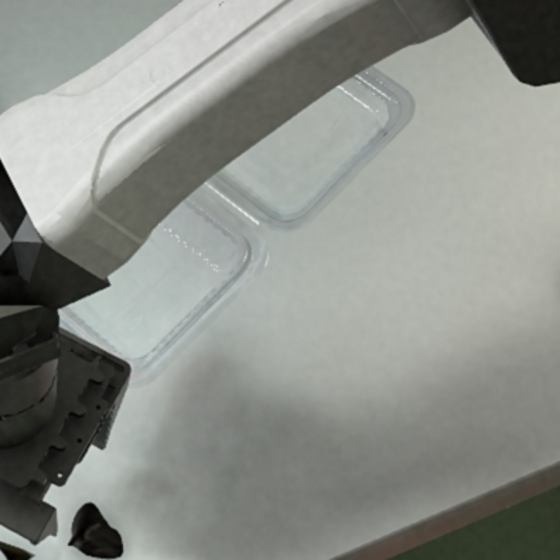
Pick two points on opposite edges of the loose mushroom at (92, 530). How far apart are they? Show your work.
Real span ≈ 3.4 cm
Opposite edges: (73, 521), (122, 545)
Span in pixels = sqrt((122 - 73)^2 + (545 - 521)^2) = 55 px
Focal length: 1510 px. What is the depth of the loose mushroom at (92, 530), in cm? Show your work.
Distance from the camera = focal length * real span / span in pixels = 1510 * 3.4 / 55 = 93.3 cm
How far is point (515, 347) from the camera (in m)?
0.913
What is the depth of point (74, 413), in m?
0.761
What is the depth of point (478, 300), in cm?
93.1
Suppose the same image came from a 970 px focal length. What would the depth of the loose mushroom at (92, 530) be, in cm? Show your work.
Distance from the camera = focal length * real span / span in pixels = 970 * 3.4 / 55 = 60.0 cm
